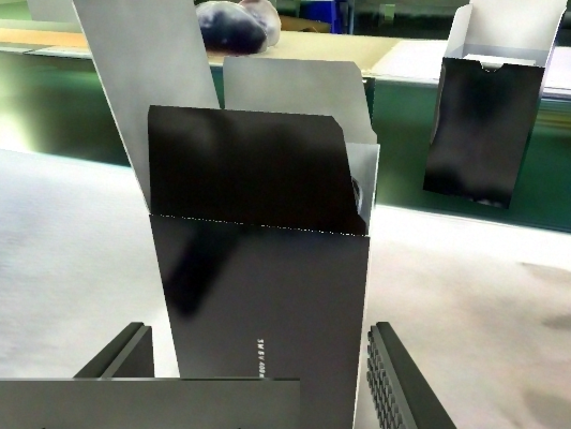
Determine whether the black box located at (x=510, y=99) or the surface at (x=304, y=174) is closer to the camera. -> the surface at (x=304, y=174)
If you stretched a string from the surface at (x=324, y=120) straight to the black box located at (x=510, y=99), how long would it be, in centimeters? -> I get 27 cm.
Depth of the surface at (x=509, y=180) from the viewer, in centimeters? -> I'd say 36 cm.
